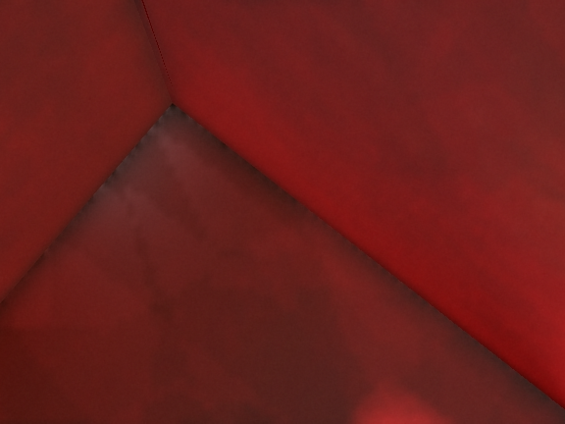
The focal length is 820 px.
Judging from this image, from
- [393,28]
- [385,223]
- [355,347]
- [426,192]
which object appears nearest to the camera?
[393,28]

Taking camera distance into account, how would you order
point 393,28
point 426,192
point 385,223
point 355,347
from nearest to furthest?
1. point 393,28
2. point 426,192
3. point 385,223
4. point 355,347

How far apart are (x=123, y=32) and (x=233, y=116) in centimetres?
2.1

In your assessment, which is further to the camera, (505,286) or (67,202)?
(67,202)

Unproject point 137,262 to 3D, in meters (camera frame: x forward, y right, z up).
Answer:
(0.136, -0.024, -0.008)

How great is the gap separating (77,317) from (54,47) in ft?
0.177

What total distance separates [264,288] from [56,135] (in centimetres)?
4.4

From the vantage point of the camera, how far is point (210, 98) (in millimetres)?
120

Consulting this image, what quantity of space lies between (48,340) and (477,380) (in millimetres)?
70

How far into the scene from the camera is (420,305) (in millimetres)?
135

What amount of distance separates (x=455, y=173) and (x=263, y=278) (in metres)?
0.061

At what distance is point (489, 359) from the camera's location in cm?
13.4

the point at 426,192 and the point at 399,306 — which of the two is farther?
the point at 399,306

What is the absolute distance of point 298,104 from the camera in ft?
0.311

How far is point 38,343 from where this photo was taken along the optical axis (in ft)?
0.436

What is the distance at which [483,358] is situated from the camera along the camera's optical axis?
13.4 cm

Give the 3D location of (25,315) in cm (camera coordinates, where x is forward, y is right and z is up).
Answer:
(13.4, -4.2, -1.7)

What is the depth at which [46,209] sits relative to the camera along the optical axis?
125 mm

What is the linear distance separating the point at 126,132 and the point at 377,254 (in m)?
0.045

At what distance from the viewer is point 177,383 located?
132 millimetres

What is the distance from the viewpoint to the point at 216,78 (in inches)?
4.28

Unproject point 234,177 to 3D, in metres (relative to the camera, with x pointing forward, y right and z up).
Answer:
(0.139, -0.008, 0.006)

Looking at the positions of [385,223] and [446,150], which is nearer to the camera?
[446,150]
